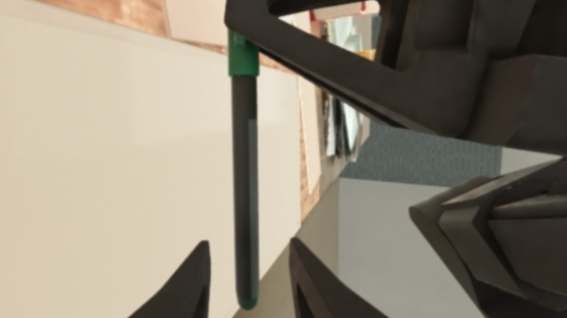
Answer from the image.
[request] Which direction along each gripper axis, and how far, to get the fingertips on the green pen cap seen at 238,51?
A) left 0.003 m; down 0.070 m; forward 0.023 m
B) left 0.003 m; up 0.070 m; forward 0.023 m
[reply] B) left 0.003 m; up 0.070 m; forward 0.023 m
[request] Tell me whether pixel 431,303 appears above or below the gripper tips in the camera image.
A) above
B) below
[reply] B) below
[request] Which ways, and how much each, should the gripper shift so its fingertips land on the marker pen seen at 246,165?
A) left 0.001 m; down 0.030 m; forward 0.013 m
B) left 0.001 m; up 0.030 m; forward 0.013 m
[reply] B) left 0.001 m; up 0.030 m; forward 0.013 m
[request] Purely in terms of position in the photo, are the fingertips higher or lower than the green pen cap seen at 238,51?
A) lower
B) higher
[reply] A) lower
